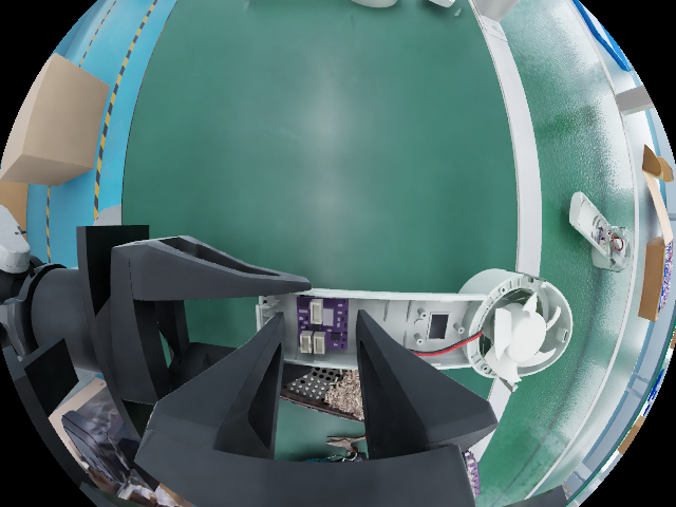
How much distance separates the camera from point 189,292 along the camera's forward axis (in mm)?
76

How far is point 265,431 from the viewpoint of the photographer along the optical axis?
75 millimetres

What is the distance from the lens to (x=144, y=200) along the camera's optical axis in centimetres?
17.2

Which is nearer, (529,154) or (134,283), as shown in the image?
(134,283)

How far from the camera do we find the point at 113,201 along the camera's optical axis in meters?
0.829

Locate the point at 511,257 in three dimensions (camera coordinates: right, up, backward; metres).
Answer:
(0.174, -0.004, -0.198)

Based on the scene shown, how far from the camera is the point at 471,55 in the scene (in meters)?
0.173

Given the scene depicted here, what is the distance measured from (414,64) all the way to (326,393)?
1.021 feet

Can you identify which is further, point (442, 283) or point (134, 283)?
point (442, 283)

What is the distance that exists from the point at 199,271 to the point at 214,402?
50mm

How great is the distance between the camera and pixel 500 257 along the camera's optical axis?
197mm

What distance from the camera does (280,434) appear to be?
8.07 inches

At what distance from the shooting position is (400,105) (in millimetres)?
177

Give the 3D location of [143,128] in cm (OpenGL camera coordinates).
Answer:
(-19.7, 12.7, -16.4)

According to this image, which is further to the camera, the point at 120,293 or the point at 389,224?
the point at 389,224

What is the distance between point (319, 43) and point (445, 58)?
12.8 cm

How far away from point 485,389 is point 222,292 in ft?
0.955
